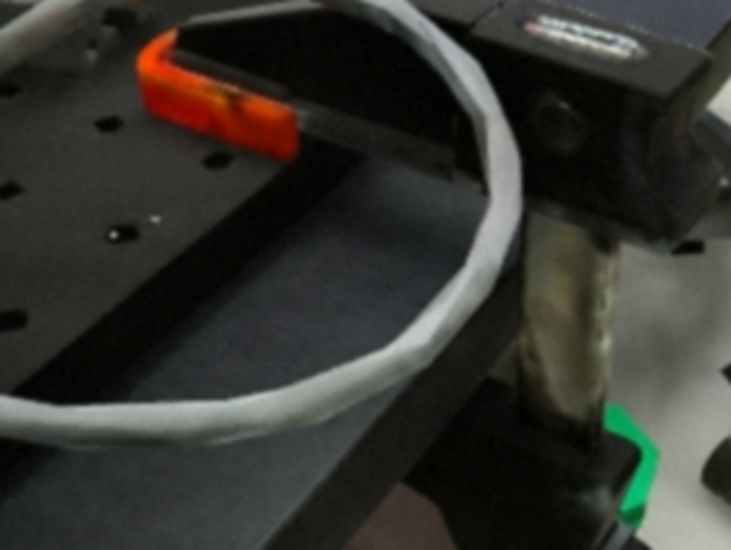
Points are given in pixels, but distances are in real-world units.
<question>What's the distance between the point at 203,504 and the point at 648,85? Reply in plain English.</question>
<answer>Just about 86 millimetres.</answer>
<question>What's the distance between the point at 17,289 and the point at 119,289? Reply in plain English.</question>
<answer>Just about 16 millimetres.</answer>
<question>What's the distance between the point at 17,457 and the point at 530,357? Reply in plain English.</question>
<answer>Just about 91 millimetres.</answer>
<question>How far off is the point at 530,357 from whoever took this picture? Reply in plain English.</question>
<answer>Estimated at 217 millimetres.</answer>
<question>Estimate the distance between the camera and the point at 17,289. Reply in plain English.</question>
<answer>It's 188 millimetres away.</answer>
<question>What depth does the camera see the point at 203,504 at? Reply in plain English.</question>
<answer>168 millimetres from the camera.</answer>
